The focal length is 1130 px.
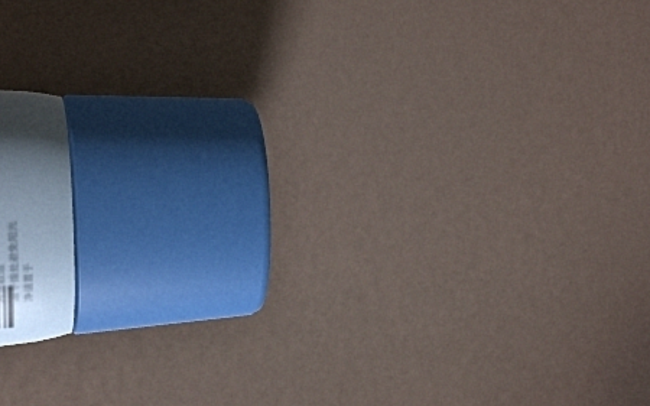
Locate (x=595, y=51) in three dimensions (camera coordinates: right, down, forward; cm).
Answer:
(6.5, -3.6, 27.2)

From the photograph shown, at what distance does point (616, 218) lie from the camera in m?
0.28

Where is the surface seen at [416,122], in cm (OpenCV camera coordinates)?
(2.0, -1.8, 25.2)

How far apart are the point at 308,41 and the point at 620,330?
106 mm

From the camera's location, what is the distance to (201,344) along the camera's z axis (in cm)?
23.1

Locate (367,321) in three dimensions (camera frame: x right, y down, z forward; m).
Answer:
(0.009, 0.026, 0.247)

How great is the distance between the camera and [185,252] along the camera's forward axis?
0.19 meters

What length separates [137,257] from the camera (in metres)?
0.19

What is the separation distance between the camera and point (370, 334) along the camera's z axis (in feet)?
0.81

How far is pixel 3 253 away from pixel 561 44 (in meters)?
0.15

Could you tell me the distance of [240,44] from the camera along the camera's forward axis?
23.4 cm

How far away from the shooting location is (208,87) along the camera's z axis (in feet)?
0.76

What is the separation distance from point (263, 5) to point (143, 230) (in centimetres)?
7.0

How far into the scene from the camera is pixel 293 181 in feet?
0.79

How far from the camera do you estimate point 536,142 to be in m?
0.27
